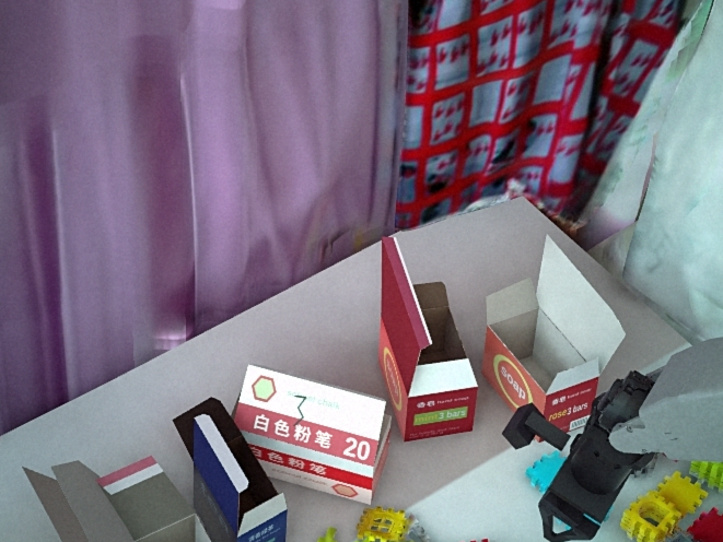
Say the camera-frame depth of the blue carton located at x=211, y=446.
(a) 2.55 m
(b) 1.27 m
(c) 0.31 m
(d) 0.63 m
a

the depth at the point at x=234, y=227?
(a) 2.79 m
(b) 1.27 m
a

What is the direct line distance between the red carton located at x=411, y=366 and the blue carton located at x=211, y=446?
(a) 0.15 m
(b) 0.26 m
b

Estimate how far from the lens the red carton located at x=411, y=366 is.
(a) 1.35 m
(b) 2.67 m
b

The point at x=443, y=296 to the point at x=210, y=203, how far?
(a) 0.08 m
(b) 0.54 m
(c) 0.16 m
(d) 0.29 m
d

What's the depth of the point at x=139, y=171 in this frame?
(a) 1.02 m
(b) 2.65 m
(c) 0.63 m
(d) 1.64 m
b

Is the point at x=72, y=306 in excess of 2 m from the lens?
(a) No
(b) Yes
b

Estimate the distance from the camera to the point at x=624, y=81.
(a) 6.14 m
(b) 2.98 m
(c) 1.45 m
b

